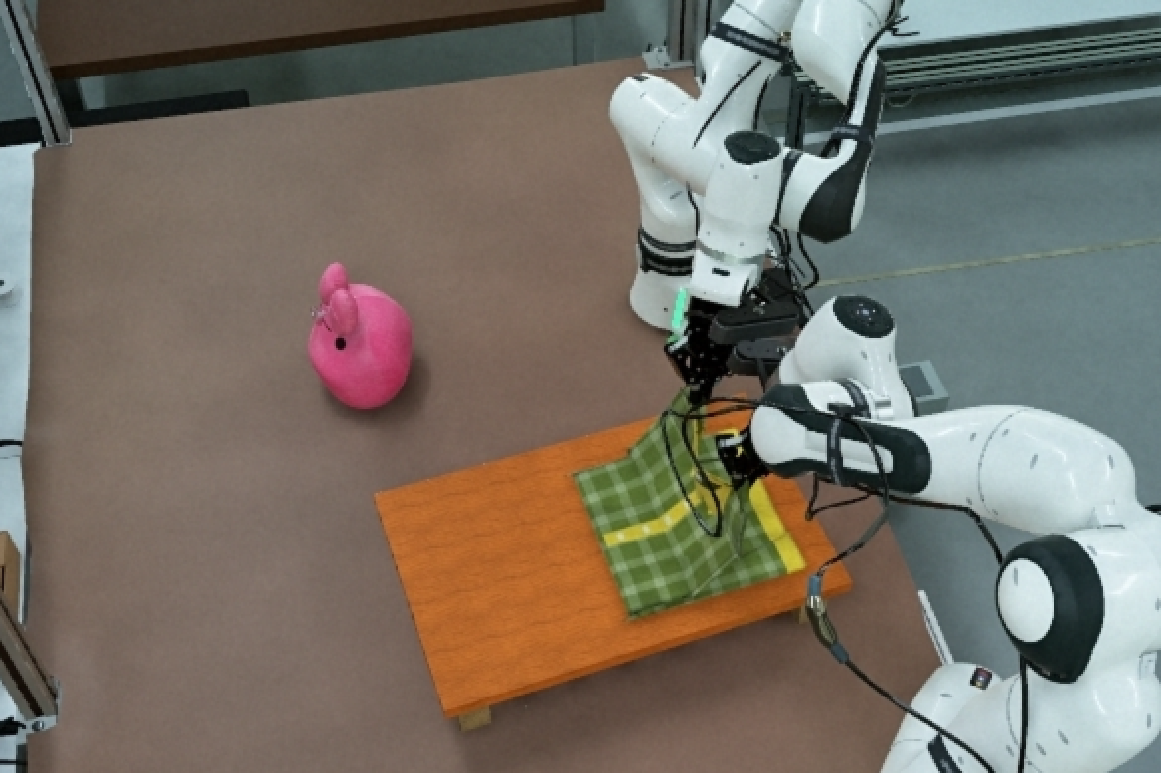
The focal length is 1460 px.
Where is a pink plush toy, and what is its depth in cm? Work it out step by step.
Position in the image: (372, 354)
Edges: (312, 314), (405, 376)
Apparent span = sqrt((405 - 312)**2 + (376 - 314)**2) = 112 px
Actual span ~ 16.4 cm
Distance from the camera = focal length * actual span / apparent span = 1460 * 16.4 / 112 = 213.8 cm
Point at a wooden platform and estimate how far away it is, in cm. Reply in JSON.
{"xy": [499, 551], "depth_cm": 194.3}
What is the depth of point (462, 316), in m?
2.372
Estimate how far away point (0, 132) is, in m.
2.810
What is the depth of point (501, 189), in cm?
258.2
